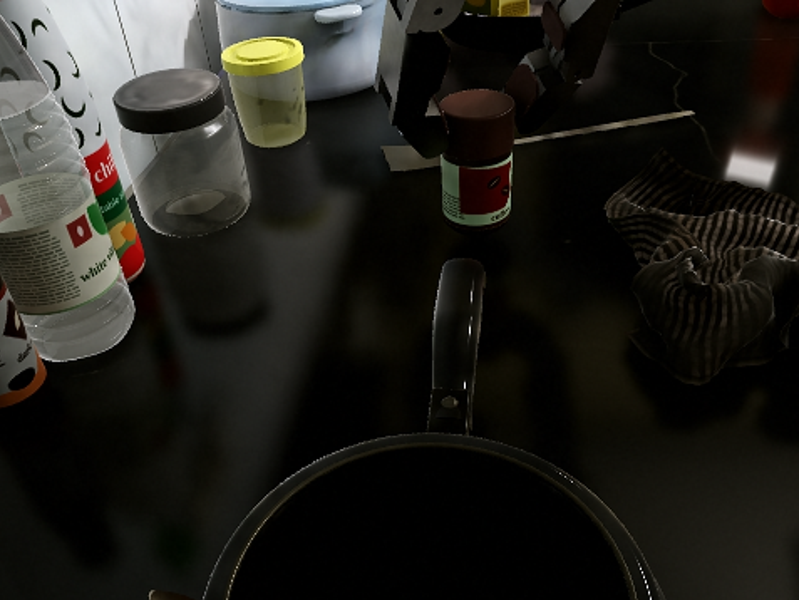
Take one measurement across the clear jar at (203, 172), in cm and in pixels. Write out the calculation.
Physical span ~ 9.3 cm
Opposite edges: (132, 186), (244, 164)
Apparent span = sqrt((244 - 132)**2 + (186 - 164)**2) = 114 px
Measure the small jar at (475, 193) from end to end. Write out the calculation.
Physical span ~ 5.1 cm
Opposite edges: (442, 194), (510, 193)
Apparent span = sqrt((510 - 442)**2 + (194 - 193)**2) = 68 px
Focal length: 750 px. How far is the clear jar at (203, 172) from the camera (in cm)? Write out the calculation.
Distance = focal length * physical span / apparent span = 750 * 9.3 / 114 = 61.2 cm
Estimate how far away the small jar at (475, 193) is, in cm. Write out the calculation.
Distance = focal length * physical span / apparent span = 750 * 5.1 / 68 = 56.2 cm
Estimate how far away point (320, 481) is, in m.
0.325
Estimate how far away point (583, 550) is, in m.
0.332
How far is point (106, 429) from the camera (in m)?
0.461
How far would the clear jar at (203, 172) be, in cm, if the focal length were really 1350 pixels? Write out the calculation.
Distance = focal length * physical span / apparent span = 1350 * 9.3 / 114 = 110.1 cm
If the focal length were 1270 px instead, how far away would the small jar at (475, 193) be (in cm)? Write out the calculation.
Distance = focal length * physical span / apparent span = 1270 * 5.1 / 68 = 95.2 cm
